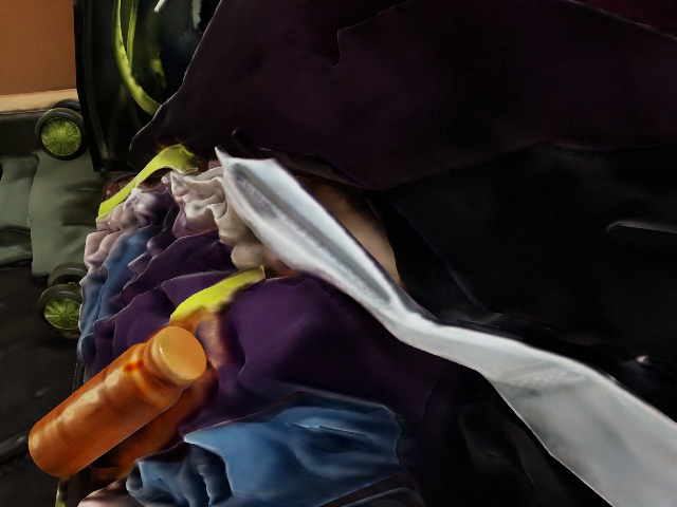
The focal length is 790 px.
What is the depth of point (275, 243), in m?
0.426
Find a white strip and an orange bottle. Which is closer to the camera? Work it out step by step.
White strip: pixel (597, 439), depth ~ 35.6 cm
Orange bottle: pixel (74, 430), depth ~ 39.9 cm
Comparison: 35.6 < 39.9
Closer to the camera: white strip
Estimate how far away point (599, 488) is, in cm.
34.3
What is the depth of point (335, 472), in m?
0.388
